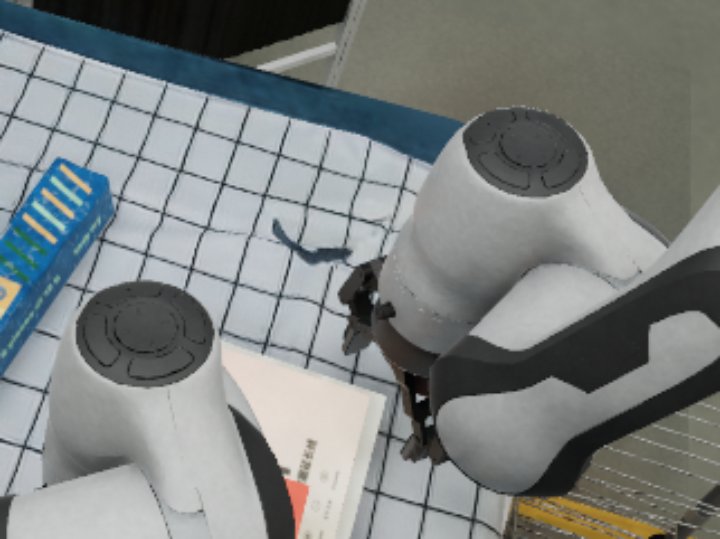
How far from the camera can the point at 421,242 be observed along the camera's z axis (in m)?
0.864

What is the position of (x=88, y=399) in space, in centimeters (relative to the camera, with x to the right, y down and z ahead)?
(-13.4, 6.4, 70.9)

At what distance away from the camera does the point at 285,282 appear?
119.0 centimetres

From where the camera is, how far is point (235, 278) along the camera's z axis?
1.182 m

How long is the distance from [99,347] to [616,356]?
250mm

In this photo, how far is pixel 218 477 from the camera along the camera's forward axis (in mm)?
707

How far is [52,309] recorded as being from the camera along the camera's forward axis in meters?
1.129

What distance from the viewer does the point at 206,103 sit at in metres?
1.262

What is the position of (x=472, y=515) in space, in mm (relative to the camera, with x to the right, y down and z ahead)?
(86, 187, 1124)

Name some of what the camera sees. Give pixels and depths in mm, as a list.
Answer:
- blue snack box [45,220]: 1119 mm

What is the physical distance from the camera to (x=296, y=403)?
1.082 m

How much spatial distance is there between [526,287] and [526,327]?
41 millimetres

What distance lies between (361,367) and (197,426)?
46.7 cm

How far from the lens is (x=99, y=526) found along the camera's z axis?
68.7cm
